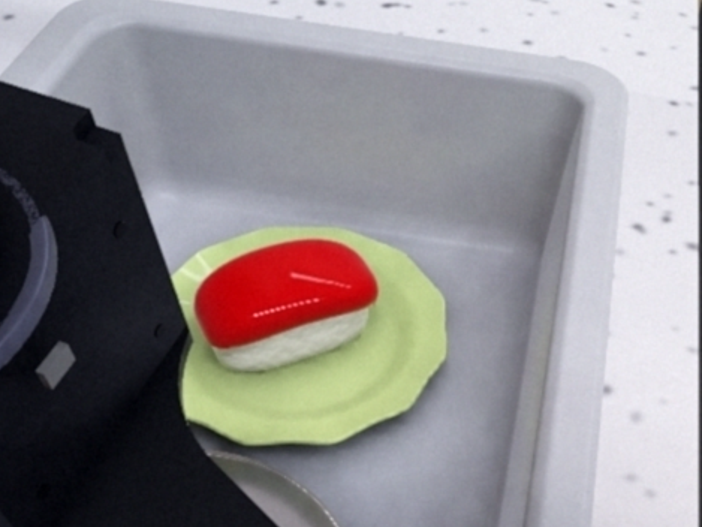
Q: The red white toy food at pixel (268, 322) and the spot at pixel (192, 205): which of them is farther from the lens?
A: The spot at pixel (192, 205) is more distant.
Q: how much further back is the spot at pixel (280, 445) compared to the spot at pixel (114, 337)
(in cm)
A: Around 14.5 cm, I think.
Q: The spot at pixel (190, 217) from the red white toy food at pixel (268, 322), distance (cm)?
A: Close to 9.3 cm.
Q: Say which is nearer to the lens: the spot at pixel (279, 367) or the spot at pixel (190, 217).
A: The spot at pixel (279, 367), I think.
